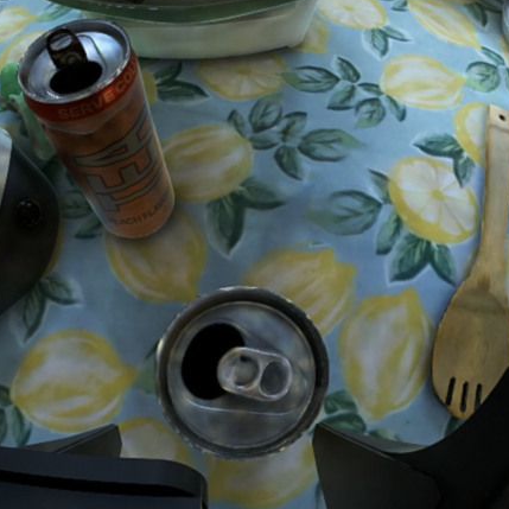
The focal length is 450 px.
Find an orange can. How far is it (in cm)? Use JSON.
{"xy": [84, 94], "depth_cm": 17.4}
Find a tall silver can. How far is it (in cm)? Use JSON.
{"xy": [243, 389], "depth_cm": 12.9}
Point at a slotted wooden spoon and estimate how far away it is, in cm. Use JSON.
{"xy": [483, 311], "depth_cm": 27.3}
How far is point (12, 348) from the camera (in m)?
0.299
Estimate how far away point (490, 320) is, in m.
0.270
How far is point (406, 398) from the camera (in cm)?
26.5
